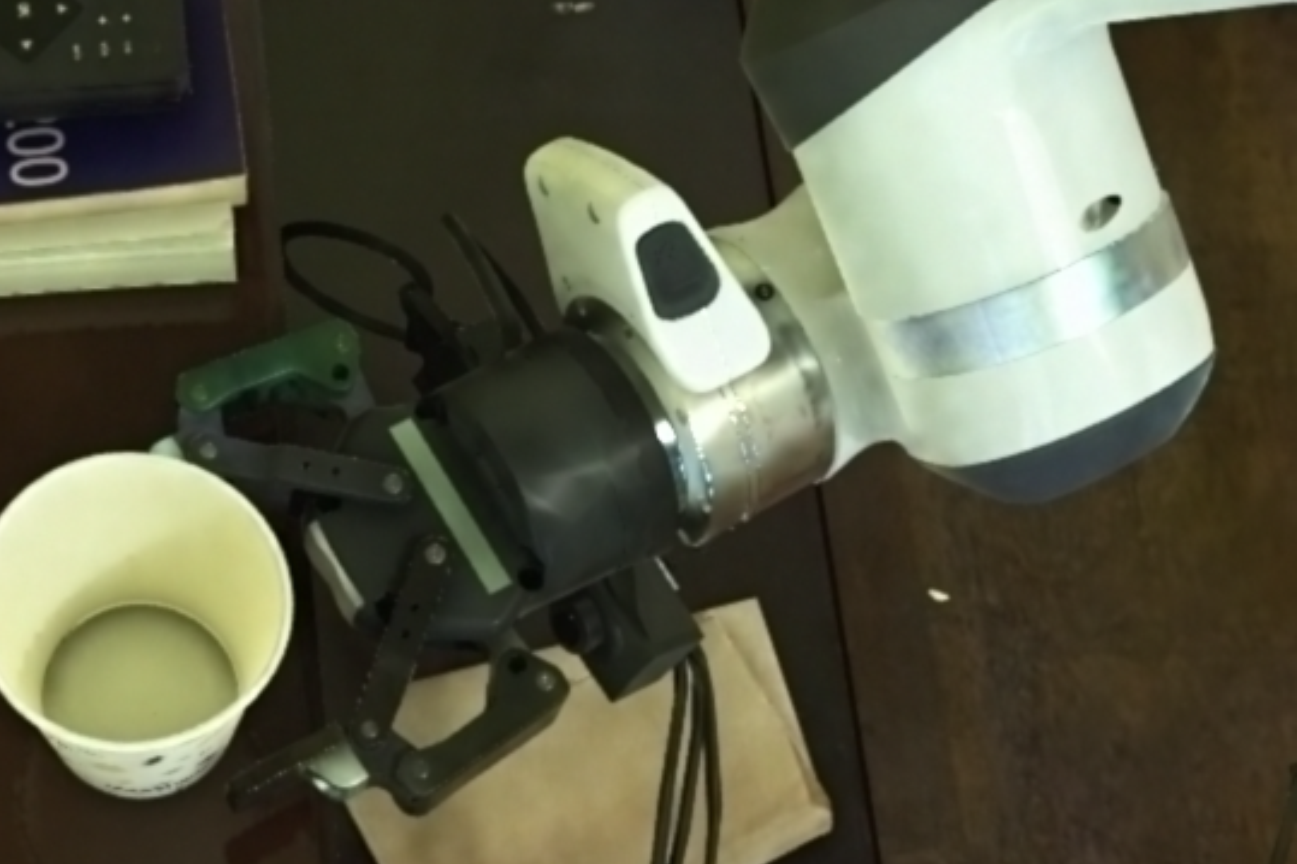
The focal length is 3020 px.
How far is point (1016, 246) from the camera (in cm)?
84.7
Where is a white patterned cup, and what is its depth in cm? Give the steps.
Pixel: (150, 578)
Endpoints: (19, 494), (240, 715)
Span in the image = √((240 − 19)² + (715 − 494)²) = 313 px
True span ≈ 9.0 cm
Distance from the camera = focal length × true span ÷ span in the image = 3020 × 9.0 ÷ 313 = 86.8 cm
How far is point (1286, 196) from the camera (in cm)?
136.2
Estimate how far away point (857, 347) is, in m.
0.925
